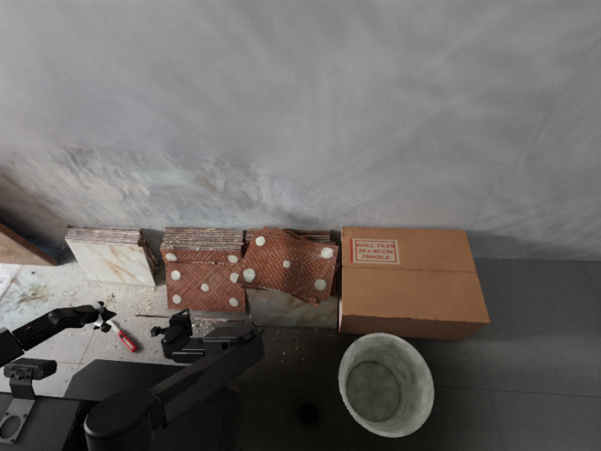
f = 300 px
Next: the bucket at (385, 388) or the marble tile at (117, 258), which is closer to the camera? The bucket
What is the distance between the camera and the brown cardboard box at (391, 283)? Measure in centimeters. 120.1 centimeters
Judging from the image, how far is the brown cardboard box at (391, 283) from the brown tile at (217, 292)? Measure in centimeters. 81.8 centimeters
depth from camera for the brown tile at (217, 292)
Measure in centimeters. 145.4 centimeters
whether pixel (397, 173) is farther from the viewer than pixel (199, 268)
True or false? False
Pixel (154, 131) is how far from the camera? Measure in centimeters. 98.8 centimeters
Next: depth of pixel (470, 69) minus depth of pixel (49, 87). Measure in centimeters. -11.8 centimeters
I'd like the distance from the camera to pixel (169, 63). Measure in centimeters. 79.5 centimeters
